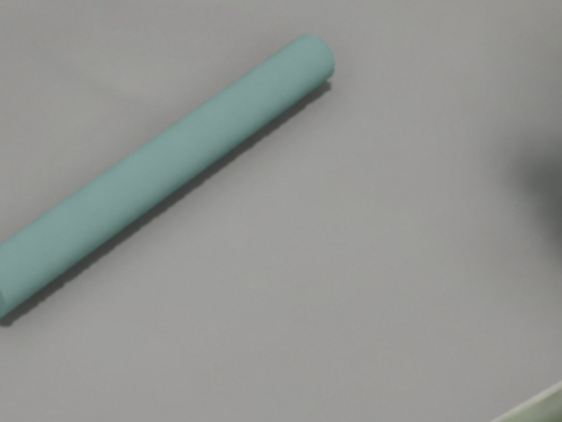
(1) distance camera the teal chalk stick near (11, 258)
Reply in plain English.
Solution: It's about 15.1 inches away.
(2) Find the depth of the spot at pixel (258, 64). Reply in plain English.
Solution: About 16.5 inches.
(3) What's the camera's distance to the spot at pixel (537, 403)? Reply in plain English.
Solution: Somewhere near 11.1 inches.
